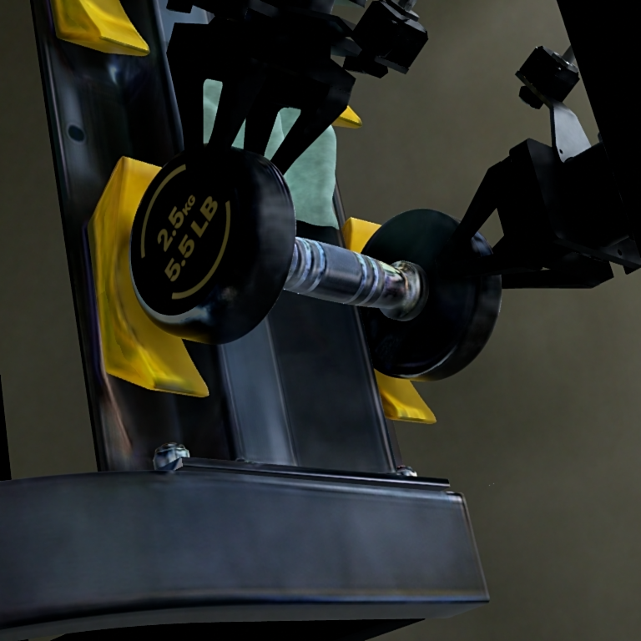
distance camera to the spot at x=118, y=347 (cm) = 77.3
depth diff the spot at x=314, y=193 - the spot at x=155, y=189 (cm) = 12.1
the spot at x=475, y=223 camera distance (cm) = 83.6
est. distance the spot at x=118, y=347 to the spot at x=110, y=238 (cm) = 6.7
